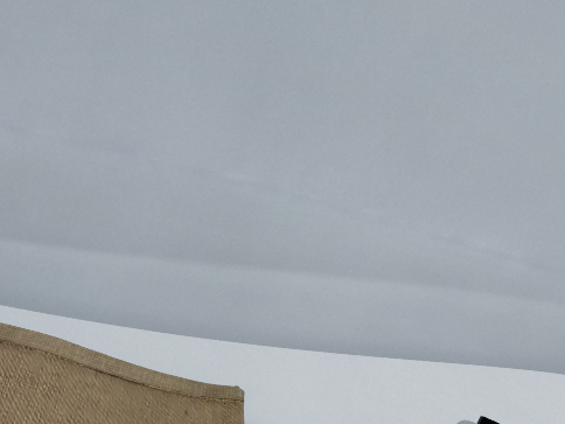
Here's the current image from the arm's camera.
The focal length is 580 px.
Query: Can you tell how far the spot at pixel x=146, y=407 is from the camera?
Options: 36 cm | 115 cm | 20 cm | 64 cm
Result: 36 cm
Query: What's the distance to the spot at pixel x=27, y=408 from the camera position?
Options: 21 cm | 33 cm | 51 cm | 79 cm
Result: 33 cm
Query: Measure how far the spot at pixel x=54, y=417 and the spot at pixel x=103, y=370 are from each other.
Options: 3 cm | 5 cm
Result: 5 cm
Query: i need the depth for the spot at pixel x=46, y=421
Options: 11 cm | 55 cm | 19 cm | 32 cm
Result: 32 cm
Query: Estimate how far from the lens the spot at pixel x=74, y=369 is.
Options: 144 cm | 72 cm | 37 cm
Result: 37 cm
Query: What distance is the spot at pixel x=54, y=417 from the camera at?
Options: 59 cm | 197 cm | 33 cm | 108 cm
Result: 33 cm
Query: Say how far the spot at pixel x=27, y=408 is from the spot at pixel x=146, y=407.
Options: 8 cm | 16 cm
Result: 8 cm
